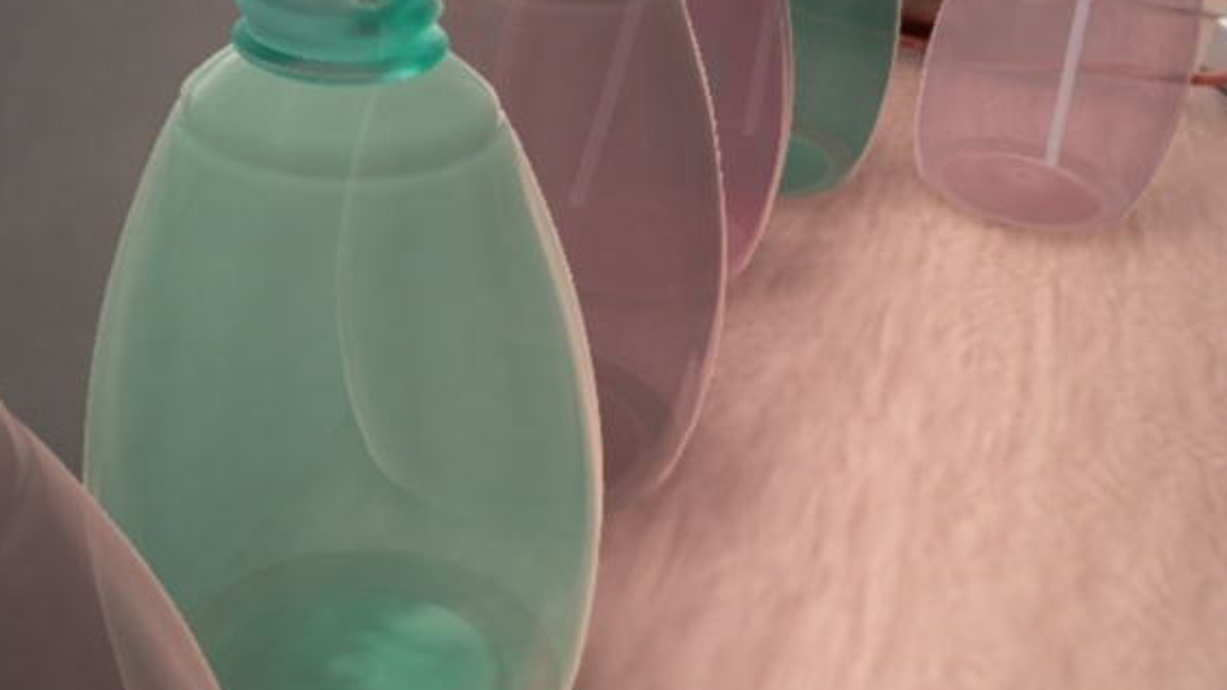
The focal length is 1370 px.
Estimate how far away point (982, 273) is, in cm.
41.6
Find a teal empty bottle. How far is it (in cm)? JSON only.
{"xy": [305, 464], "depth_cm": 18.2}
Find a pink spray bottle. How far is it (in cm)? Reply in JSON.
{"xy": [1067, 131], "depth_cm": 41.3}
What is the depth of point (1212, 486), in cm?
33.5
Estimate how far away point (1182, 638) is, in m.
0.29
